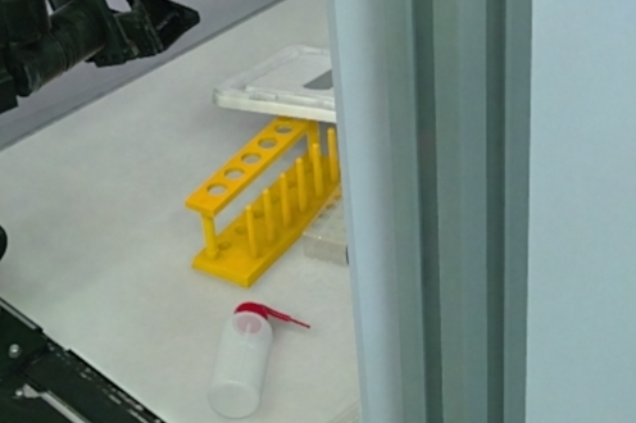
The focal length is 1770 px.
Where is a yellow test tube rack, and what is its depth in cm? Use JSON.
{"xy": [291, 217], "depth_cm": 199.5}
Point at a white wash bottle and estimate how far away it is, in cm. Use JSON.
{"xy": [241, 369], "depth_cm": 174.6}
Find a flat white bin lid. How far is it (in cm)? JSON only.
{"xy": [286, 73], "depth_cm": 210.3}
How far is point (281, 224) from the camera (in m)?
1.985
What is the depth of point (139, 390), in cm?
181.1
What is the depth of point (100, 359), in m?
1.852
